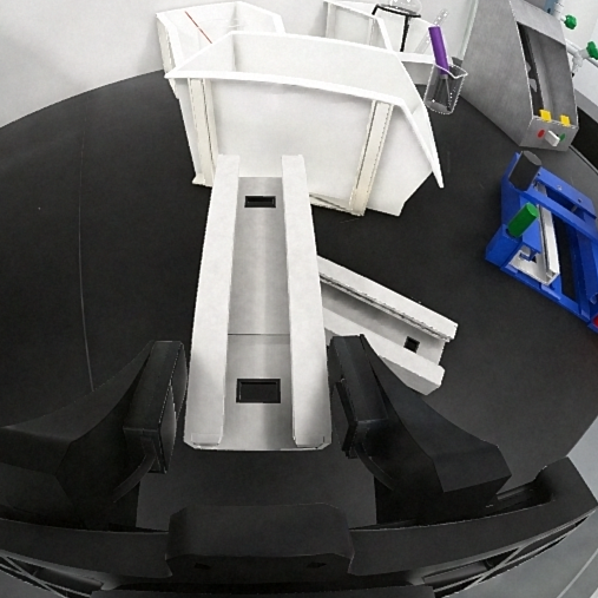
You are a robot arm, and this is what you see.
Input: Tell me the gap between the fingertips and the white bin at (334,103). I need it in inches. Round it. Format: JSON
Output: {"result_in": 7}
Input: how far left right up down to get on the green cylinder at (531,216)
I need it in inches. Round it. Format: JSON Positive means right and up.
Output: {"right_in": 8, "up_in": 2}
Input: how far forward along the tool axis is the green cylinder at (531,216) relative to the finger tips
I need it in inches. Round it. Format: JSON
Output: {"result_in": 4}
